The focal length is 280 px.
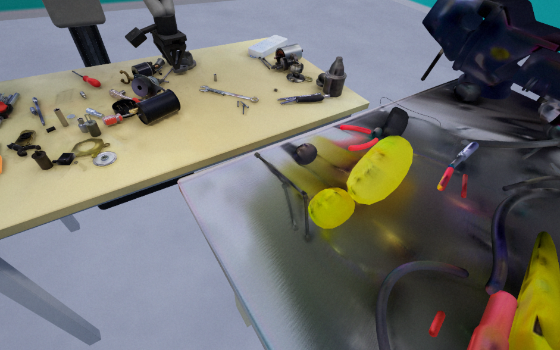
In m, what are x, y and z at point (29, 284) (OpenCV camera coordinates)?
(-0.655, 0.286, 0.732)

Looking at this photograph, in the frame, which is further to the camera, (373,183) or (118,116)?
(118,116)

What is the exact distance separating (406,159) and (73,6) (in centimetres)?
120.6

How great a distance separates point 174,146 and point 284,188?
0.35 meters

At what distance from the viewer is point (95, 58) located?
1.22 metres

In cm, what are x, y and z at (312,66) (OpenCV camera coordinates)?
(13.3, -44.6, 114.5)

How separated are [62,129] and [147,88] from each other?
0.821ft

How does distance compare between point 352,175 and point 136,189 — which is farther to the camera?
point 136,189

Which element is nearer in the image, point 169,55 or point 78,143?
point 78,143

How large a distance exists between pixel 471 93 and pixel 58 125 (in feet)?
3.99

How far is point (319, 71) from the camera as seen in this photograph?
1.12 meters

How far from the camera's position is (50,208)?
0.58 meters

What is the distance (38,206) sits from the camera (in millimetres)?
586

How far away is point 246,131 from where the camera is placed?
31.99 inches

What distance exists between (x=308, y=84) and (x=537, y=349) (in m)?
0.91

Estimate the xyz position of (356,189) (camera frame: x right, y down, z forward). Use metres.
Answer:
(0.154, 0.029, 0.555)

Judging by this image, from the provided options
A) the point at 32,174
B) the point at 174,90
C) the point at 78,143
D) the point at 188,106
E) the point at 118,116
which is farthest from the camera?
the point at 174,90

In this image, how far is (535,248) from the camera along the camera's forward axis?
1.672ft

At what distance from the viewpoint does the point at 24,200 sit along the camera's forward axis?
0.59 m

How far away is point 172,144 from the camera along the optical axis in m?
0.75

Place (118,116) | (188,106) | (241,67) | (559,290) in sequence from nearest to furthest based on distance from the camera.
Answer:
(559,290) < (118,116) < (188,106) < (241,67)

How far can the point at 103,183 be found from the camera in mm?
642

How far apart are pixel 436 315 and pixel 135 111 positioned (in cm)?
81.6
